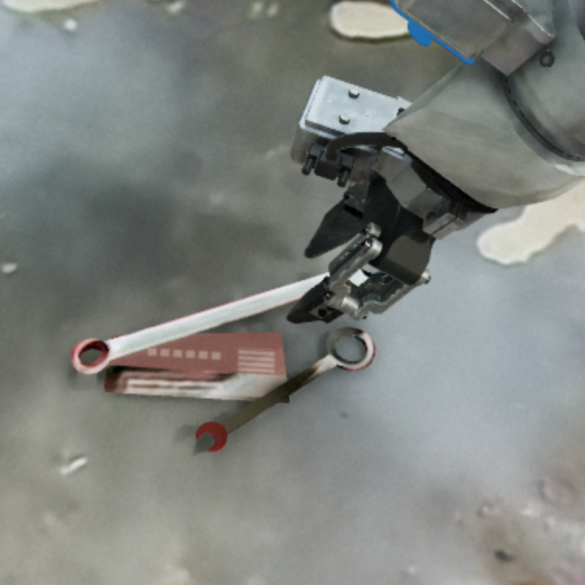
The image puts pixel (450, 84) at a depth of 12 inches.
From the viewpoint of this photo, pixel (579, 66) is 11 inches away.
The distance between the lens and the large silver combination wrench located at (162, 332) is 18 inches.
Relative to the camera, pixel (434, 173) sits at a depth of 14 inches.
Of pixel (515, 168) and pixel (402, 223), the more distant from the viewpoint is pixel (402, 223).
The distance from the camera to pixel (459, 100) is 12 inches.
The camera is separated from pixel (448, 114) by 12 inches.
